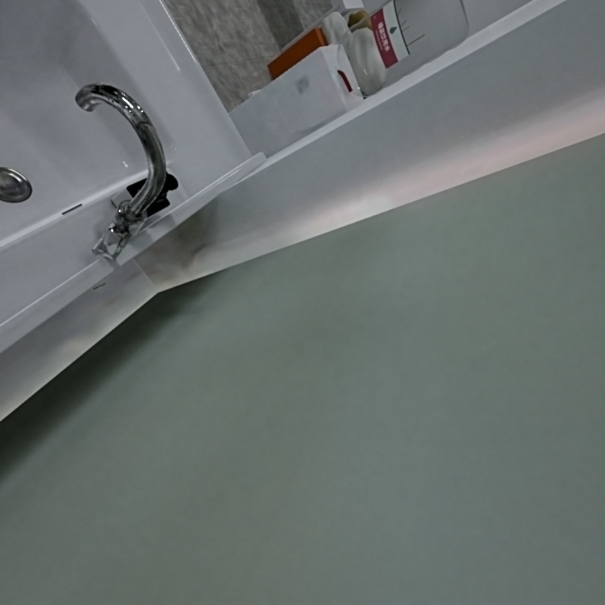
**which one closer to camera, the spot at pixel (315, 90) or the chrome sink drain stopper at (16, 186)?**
the chrome sink drain stopper at (16, 186)

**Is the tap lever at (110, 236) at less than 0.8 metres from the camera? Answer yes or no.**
yes

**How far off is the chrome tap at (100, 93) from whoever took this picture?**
0.40 metres

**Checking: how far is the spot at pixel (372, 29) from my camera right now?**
1.36 metres

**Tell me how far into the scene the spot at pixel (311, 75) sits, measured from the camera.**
1.46 metres

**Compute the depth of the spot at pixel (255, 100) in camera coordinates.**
1.61 metres

